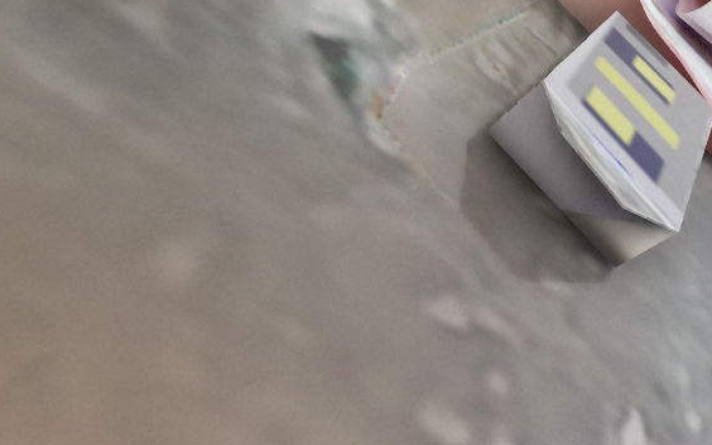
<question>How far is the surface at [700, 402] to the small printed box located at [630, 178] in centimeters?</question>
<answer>6.3 cm</answer>
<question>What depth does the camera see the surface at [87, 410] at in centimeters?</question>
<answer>11.0 cm</answer>
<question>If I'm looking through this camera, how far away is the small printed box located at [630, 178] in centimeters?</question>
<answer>18.0 cm</answer>
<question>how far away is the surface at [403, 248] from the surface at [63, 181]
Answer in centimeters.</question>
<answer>6.8 cm</answer>
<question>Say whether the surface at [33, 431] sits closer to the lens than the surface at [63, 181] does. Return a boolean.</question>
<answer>True</answer>
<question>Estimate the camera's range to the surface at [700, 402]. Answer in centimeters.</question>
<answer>19.2 cm</answer>
